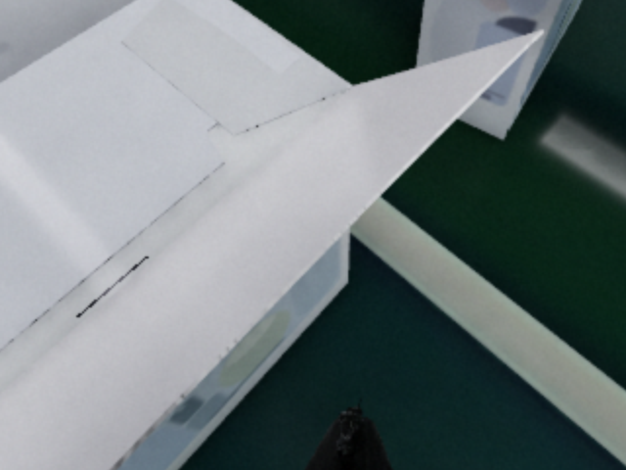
am i right that the surface at column 374, row 28 is further from camera than the surface at column 155, row 181
Write 1 for yes and 0 for no.
1
Along the camera's optical axis, how much farther is the surface at column 548, row 408 than the surface at column 329, row 451? (Unit: inches) Digits only.
9.6
depth of the surface at column 366, row 38
(Unit: inches) Digits only.
17.9
Please report the distance between the lens and the surface at column 605, row 341. (Unit: inches) Digits only.
13.3
Let me check the distance from the surface at column 374, row 28 to the surface at column 366, row 38. (Unit: inches) Digits only.
0.6
